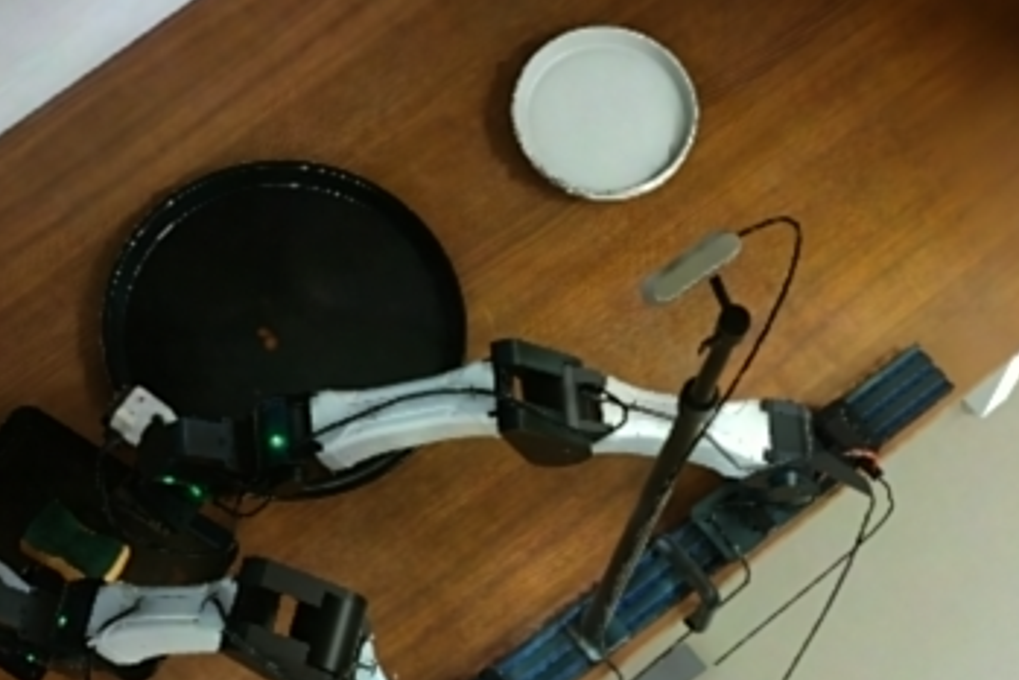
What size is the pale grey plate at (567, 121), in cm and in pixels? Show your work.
Actual span ~ 17.9 cm
Opposite edges: (543, 48), (667, 172)
Span in the image = sqrt((667 - 543)**2 + (172 - 48)**2) = 175 px
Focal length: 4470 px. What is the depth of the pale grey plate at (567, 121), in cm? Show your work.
Distance = focal length * actual span / span in the image = 4470 * 17.9 / 175 = 457.2 cm
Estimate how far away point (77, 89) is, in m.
4.496
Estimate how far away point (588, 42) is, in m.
4.545
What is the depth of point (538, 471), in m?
4.422
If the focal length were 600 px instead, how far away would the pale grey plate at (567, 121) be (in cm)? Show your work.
Distance = focal length * actual span / span in the image = 600 * 17.9 / 175 = 61.4 cm
